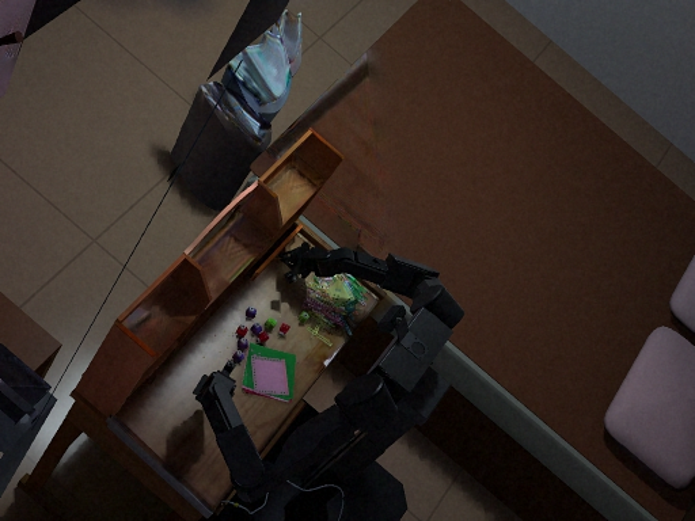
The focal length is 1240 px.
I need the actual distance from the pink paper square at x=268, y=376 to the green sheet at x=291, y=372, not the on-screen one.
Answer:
roughly 0.3 ft
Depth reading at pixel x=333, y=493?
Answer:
roughly 12.7 ft
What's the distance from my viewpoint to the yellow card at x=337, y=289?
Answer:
roughly 12.9 ft
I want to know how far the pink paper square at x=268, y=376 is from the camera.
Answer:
roughly 12.2 ft
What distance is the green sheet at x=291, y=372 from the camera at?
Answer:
roughly 12.3 ft
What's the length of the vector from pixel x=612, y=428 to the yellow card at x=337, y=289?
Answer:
roughly 3.9 ft
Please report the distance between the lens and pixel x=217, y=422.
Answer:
roughly 10.7 ft
